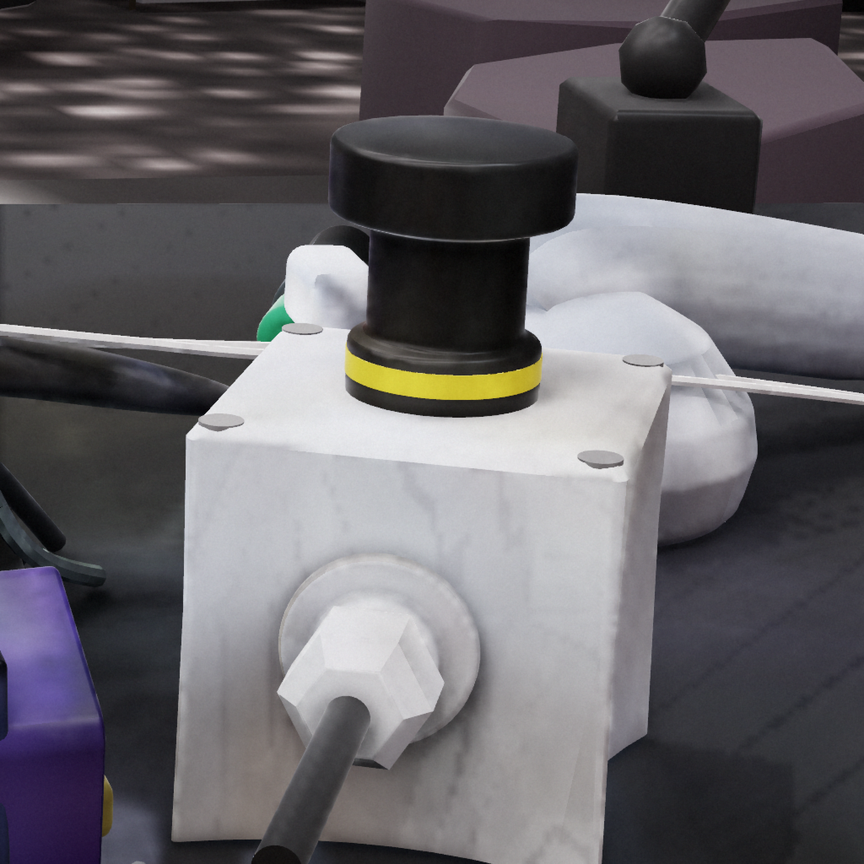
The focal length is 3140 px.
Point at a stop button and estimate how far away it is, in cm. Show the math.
Pixel: (426, 623)
Edge pixels: (412, 849), (440, 115)
Apparent size = sqrt((440 - 412)**2 + (849 - 115)**2) = 735 px
Real size ~ 11.8 cm
Depth = focal length * real size / apparent size = 3140 * 11.8 / 735 = 50.4 cm
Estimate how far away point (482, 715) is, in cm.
49.8
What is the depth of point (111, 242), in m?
0.918
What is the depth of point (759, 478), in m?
0.721
